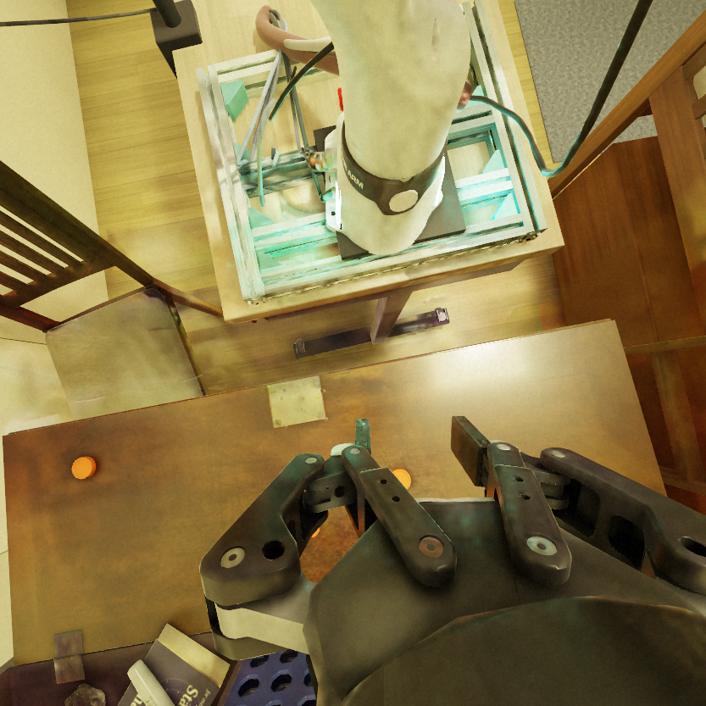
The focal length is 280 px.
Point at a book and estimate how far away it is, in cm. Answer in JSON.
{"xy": [199, 667], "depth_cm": 37.1}
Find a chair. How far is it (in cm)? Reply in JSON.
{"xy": [118, 361], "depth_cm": 77.0}
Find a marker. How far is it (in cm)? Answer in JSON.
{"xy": [148, 686], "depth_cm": 35.3}
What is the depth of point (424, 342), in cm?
122.3
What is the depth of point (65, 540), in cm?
41.6
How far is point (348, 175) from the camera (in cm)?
33.4
